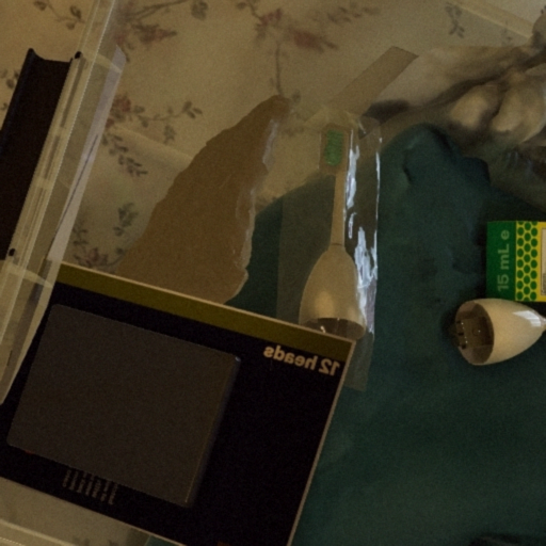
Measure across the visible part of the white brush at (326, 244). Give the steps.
Actual span ≈ 5.6 cm
Edge pixels: (279, 242), (376, 247)
Apparent span = √((376 - 279)² + (247 - 242)²) = 97 px
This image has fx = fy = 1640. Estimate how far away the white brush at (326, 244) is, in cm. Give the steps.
Distance from the camera = focal length × actual span / apparent span = 1640 × 5.6 / 97 = 94.7 cm
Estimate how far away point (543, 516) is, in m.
0.90
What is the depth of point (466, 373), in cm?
91.3
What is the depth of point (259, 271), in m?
1.02
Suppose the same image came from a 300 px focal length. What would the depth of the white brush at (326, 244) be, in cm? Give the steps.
Distance from the camera = focal length × actual span / apparent span = 300 × 5.6 / 97 = 17.3 cm
